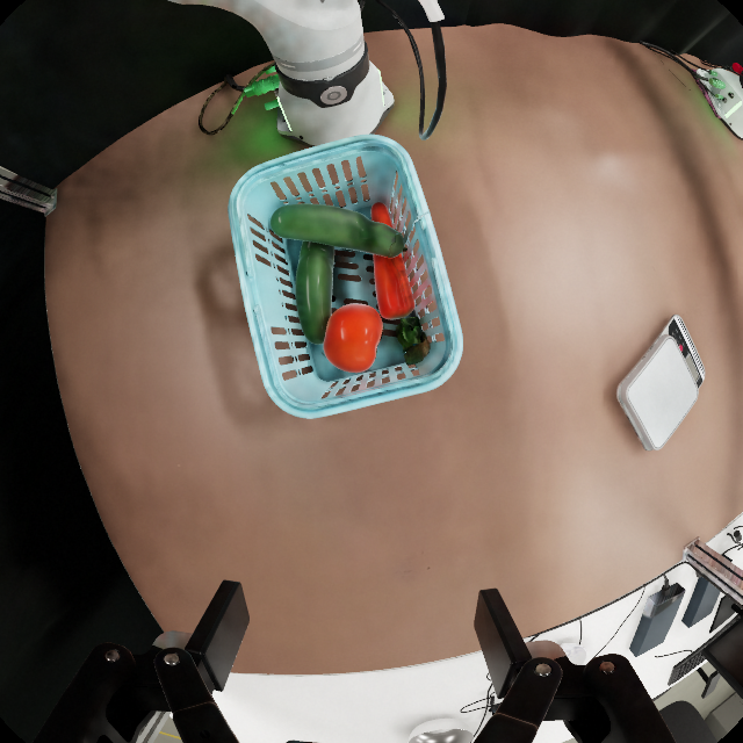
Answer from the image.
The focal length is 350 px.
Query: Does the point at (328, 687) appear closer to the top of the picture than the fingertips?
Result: No.
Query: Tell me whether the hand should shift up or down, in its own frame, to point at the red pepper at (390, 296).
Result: For pointing at the red pepper at (390, 296), the required vertical shift in the gripper's own frame is up.
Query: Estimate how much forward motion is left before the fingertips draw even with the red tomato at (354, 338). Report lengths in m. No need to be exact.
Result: 0.27 meters forward.
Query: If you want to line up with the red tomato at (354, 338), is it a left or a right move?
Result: Left for the red tomato at (354, 338).
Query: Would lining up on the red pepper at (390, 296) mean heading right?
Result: yes
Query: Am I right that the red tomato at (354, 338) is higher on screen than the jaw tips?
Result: Yes.
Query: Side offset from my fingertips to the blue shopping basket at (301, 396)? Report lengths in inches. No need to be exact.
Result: Just about 3 inches to the left.
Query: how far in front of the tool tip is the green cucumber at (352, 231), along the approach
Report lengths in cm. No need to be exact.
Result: 29 centimeters forward.
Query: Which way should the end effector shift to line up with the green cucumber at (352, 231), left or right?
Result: Left for the green cucumber at (352, 231).
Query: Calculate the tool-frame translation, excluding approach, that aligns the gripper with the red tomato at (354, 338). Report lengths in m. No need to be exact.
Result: It's 0.01 meters to the left and 0.10 meters up in the gripper's frame.
